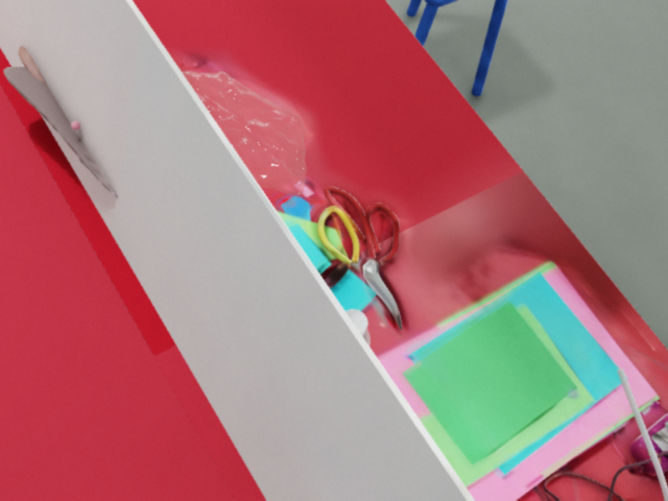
Question: Find the depth of the red handled scissors at (374, 279).
A) 9.44 m
B) 2.40 m
C) 1.21 m
D) 4.76 m
Answer: C

Question: Find the depth of the long white stick at (657, 467).
A) 1.65 m
B) 1.02 m
Answer: B

Question: Find the depth of the yellow handled scissors at (337, 271).
A) 1.19 m
B) 2.45 m
C) 1.71 m
D) 0.83 m
Answer: A

Question: Find the depth of the blue stool at (481, 67).
A) 2.31 m
B) 5.07 m
Answer: A

Question: Find the depth of the surface at (208, 375).
A) 4.51 m
B) 2.18 m
C) 9.36 m
D) 1.05 m
Answer: D

Question: Find the depth of the surface at (537, 261).
A) 2.58 m
B) 5.20 m
C) 10.47 m
D) 1.28 m
Answer: D

Question: Need depth of the surface at (551, 294) from the camera.
A) 0.79 m
B) 1.26 m
Answer: B

Question: the depth at the surface at (633, 133)?
A) 2.47 m
B) 1.28 m
C) 0.67 m
D) 4.75 m
Answer: A

